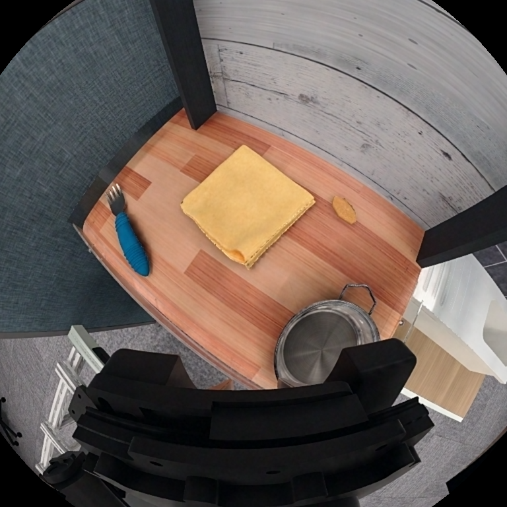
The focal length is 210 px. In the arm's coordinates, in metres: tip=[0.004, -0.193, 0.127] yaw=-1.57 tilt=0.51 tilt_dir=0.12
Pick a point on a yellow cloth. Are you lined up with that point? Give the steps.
Yellow cloth: pixel (241, 205)
Going straight down, the gripper lands at: (257, 364)
Offset right in the image ≈ -0.012 m
Offset up in the image ≈ 0.158 m
Image right, in the arm's axes = (cos(yaw), sin(yaw)) = (cos(-1.57), sin(-1.57)) = (0.001, -1.000)
Image up, in the arm's axes = (-sin(yaw), cos(yaw)) = (1.000, 0.001)
Move = offset right × image right + offset up × image up = -0.012 × (0.001, -1.000) + 0.158 × (1.000, 0.001) = (0.158, 0.012) m
Target = tip + move = (0.004, -0.193) + (0.158, 0.012) = (0.162, -0.181) m
Distance to move = √(0.158² + 0.012²) = 0.158 m
Lined up (within 0.02 m)? 0.158 ≥ 0.02, so no
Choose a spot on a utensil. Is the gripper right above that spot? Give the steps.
Utensil: pixel (142, 269)
Going straight down, the gripper lands at: (257, 364)
Offset right in the image ≈ -0.117 m
Offset up in the image ≈ 0.094 m
Image right, in the arm's axes = (cos(yaw), sin(yaw)) = (cos(-1.57), sin(-1.57)) = (0.001, -1.000)
Image up, in the arm's axes = (-sin(yaw), cos(yaw)) = (1.000, 0.001)
Move = offset right × image right + offset up × image up = -0.117 × (0.001, -1.000) + 0.094 × (1.000, 0.001) = (0.094, 0.117) m
Target = tip + move = (0.004, -0.193) + (0.094, 0.117) = (0.098, -0.076) m
Distance to move = √(0.094² + 0.117²) = 0.150 m
Lined up (within 0.02 m)? 0.150 ≥ 0.02, so no
